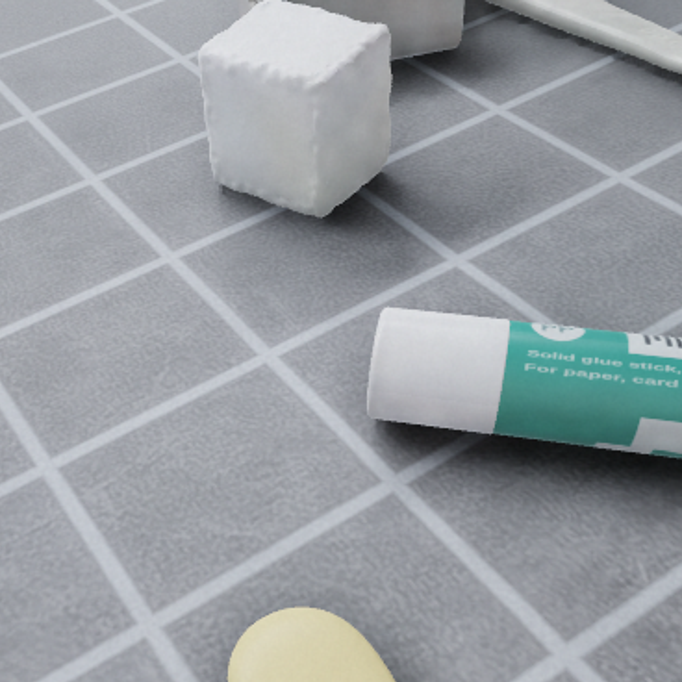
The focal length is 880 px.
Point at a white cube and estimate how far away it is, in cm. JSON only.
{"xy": [328, 95], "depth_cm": 17.3}
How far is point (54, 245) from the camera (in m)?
0.201
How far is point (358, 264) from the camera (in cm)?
18.7
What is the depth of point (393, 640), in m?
0.130
